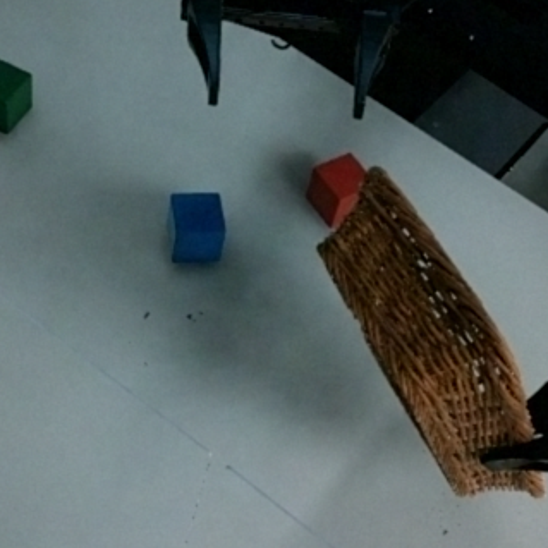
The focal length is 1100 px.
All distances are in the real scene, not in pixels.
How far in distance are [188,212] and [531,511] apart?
0.426m

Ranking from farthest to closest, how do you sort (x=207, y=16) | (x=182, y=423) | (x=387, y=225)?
(x=182, y=423)
(x=207, y=16)
(x=387, y=225)

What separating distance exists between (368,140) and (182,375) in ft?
1.232

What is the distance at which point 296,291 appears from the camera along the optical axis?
109.2 cm

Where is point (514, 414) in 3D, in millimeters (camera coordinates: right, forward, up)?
(158, 715, -92)

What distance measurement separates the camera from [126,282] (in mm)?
1064

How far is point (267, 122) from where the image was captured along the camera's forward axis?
121.8cm

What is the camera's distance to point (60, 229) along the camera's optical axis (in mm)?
1088

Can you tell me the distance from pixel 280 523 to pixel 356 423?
0.125 metres

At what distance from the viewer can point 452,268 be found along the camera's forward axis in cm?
69.5

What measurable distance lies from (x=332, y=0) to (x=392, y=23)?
4.8cm

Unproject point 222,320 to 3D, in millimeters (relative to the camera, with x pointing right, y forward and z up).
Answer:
(-49, 1058, -45)

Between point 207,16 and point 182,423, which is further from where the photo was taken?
point 182,423

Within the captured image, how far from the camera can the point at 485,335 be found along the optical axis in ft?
2.207

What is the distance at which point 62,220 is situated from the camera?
1094 mm

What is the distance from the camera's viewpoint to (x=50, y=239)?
107.8 cm
